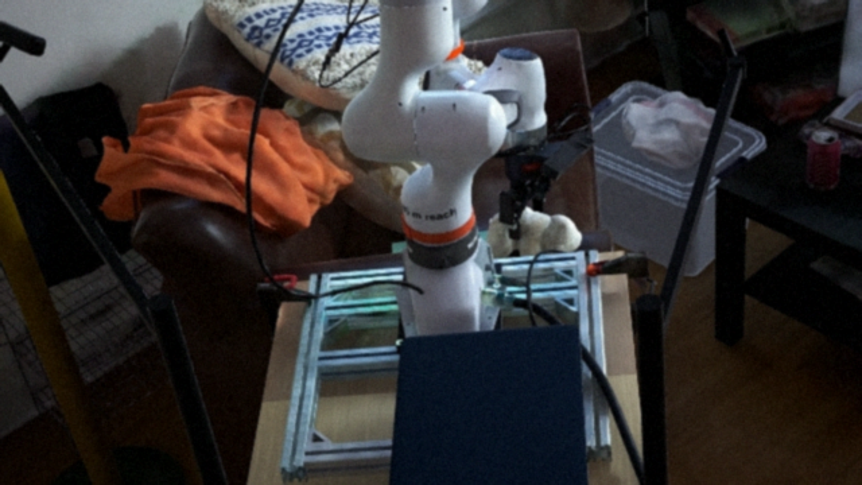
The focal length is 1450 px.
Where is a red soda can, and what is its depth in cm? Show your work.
Location: (820, 181)
Edges: (821, 191), (825, 129)
Span in the image = sqrt((825 - 821)^2 + (191 - 129)^2) = 62 px
Actual span: about 12.9 cm
Distance from the camera = focal length * actual span / span in the image = 1450 * 12.9 / 62 = 301.7 cm
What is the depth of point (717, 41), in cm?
379.5
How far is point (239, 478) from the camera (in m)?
3.027
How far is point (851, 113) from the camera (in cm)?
318.2
